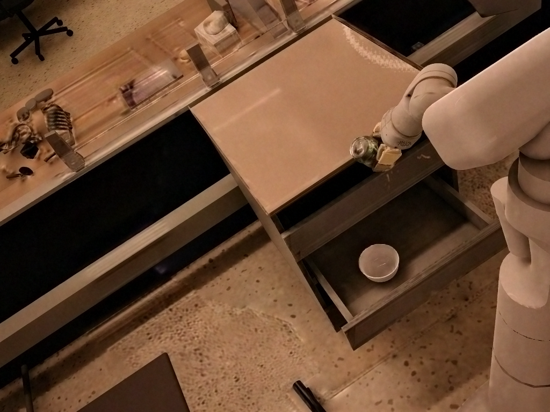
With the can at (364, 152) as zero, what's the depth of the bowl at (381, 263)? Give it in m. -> about 0.44 meters
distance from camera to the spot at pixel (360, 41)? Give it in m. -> about 1.68 meters
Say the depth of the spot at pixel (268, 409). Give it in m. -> about 1.90 meters
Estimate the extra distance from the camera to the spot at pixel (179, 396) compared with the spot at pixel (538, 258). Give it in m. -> about 0.44 meters
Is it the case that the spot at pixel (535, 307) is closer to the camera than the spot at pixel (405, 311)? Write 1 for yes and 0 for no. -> 1
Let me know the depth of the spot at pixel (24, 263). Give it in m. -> about 1.99 meters
